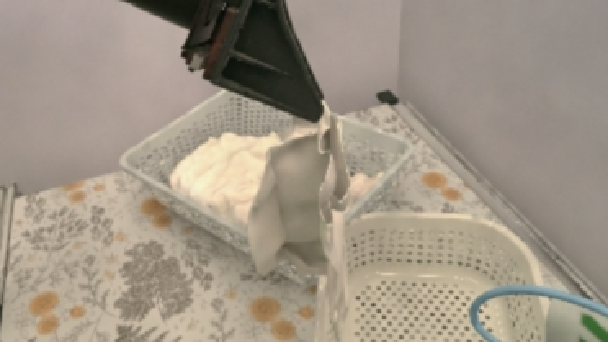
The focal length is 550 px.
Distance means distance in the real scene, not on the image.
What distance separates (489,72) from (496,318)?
13.87 inches

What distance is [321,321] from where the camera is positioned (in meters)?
0.58

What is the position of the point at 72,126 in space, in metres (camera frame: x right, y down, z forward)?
(-0.402, -0.077, 0.931)

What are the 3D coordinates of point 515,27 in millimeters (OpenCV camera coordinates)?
(279, -191, 738)

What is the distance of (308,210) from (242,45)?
0.17m

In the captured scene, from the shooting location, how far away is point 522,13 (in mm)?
720

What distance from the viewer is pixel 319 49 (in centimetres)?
101.0

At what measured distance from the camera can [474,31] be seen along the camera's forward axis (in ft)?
2.71

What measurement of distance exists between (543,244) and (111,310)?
0.60 metres

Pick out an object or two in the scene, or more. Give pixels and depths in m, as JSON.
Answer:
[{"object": "blue hanger", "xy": [518, 288], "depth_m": 0.232}, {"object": "rectangular basket", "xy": [139, 151], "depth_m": 0.835}, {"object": "white cloth", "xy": [308, 208], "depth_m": 0.475}]

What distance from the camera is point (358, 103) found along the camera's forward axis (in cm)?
111.3

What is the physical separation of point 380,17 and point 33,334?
76.4 cm

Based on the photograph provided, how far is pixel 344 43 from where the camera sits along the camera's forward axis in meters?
1.02

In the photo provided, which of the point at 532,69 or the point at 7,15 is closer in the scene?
the point at 532,69

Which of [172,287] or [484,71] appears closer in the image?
[172,287]

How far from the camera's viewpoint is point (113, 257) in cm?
79.4

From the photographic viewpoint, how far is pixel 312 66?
1.02 metres

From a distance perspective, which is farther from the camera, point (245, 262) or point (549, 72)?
point (245, 262)
